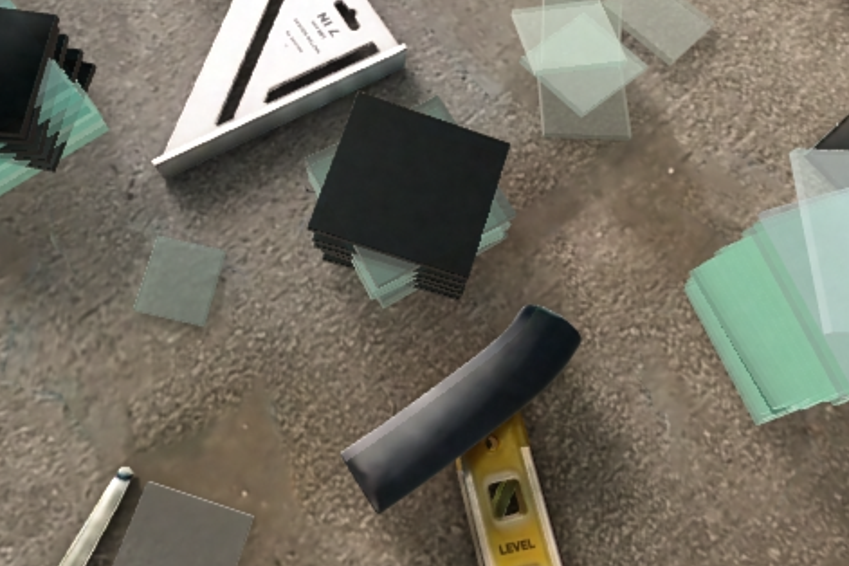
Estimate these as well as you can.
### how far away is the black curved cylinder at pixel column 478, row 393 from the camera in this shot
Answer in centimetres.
Roughly 30.3 cm.

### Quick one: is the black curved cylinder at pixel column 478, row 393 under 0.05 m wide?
yes

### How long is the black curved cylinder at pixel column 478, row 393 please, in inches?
About 5.7 in.

